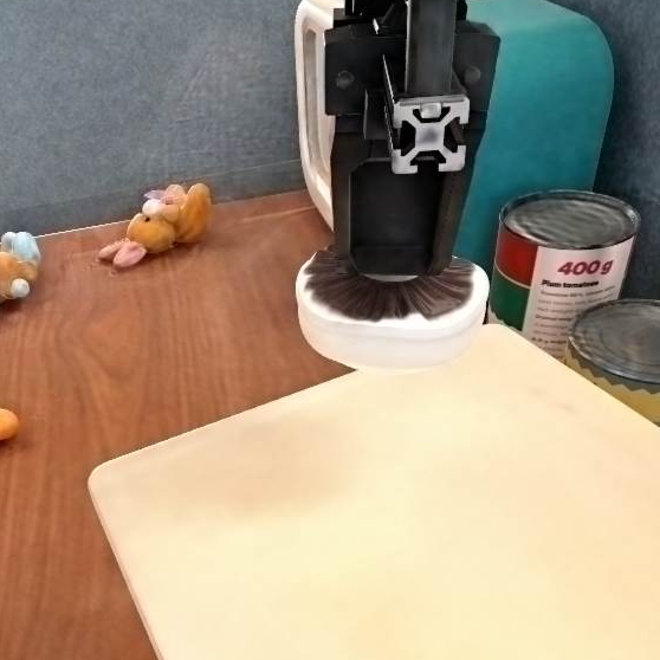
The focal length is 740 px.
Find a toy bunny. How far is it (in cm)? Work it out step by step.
Location: (151, 222)
Edges: (144, 203), (162, 250)
Size in pixels = sqrt((162 - 144)^2 + (250 - 203)^2) = 50 px
Physical size ≈ 3.6 cm
Depth = focal length * physical size / size in pixels = 740 * 3.6 / 50 = 53.3 cm
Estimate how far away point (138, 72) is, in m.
0.596
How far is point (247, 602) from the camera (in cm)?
17.2
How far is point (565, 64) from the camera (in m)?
0.354
